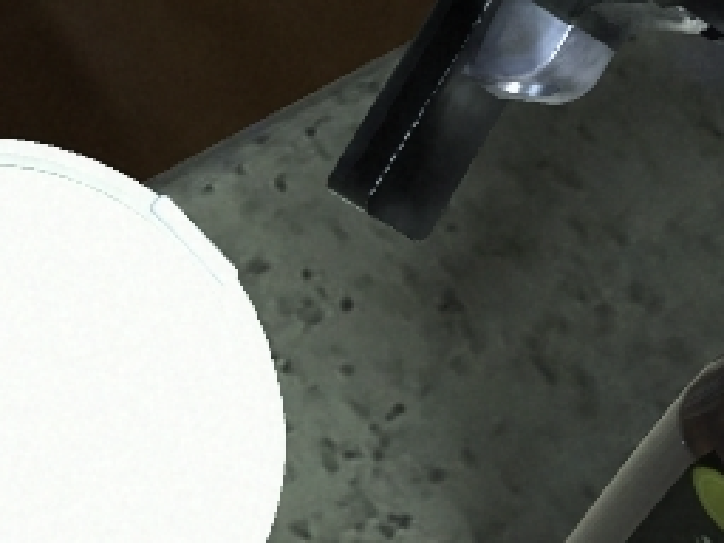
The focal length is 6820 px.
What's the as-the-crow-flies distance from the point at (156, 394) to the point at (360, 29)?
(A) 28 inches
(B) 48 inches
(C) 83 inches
B
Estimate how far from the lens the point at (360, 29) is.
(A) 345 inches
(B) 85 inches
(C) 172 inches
B
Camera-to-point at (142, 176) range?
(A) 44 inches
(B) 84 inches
B
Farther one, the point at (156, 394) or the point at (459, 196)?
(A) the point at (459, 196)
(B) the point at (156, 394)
A
